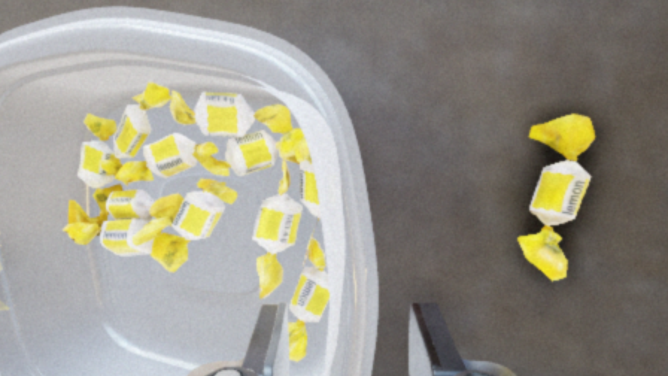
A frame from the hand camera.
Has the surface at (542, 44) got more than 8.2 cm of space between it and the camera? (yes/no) yes
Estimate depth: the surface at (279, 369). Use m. approximately 0.112 m
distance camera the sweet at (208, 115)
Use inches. approximately 8.1 in
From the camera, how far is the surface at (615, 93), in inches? approximately 6.7 in
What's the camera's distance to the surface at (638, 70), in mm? approximately 166 mm
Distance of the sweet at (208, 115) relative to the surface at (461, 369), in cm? approximately 14.6 cm
